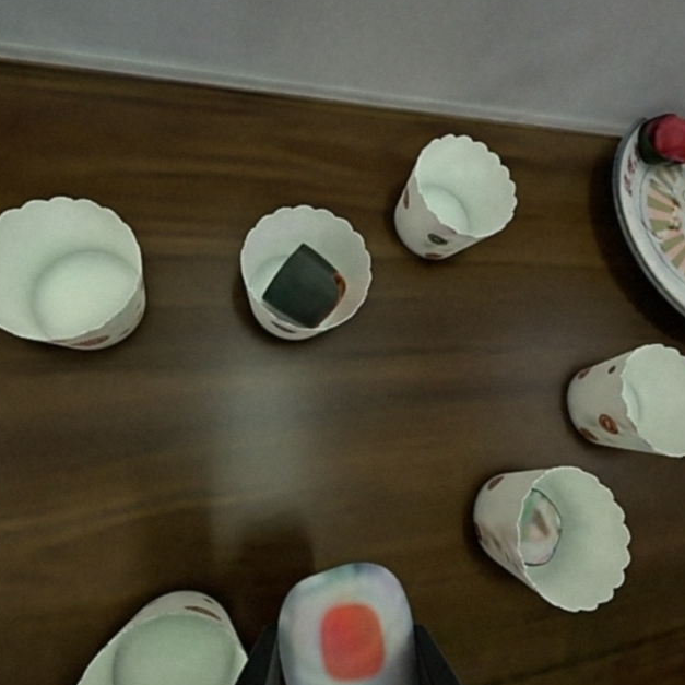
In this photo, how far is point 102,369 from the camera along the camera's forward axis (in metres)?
0.201

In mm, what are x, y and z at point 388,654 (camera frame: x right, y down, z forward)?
(11, 75, 102)

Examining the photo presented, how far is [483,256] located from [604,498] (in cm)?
15.2

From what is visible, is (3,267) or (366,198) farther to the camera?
(366,198)

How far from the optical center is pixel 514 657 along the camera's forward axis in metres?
0.222

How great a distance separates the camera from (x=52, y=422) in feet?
0.625

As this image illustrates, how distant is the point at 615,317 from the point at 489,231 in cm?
12.3

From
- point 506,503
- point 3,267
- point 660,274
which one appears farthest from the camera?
point 660,274

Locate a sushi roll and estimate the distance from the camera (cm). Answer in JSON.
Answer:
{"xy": [335, 622], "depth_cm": 10.6}

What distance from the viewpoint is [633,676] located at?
237 mm

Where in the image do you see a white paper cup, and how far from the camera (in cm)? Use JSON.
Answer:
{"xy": [602, 555], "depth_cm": 21.1}

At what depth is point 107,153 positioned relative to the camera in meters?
0.224

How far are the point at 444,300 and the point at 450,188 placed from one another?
0.074m

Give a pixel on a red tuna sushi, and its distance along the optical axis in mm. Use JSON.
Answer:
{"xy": [658, 137], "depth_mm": 295}

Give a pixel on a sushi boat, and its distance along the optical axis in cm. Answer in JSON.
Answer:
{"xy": [314, 283], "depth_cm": 18.0}

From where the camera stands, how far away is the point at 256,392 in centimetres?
21.7

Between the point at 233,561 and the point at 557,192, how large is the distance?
0.312 meters

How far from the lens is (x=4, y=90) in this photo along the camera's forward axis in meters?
0.217

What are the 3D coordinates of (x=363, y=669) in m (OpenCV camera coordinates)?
(0.005, 0.077, 0.101)

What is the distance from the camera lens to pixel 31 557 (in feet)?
0.583
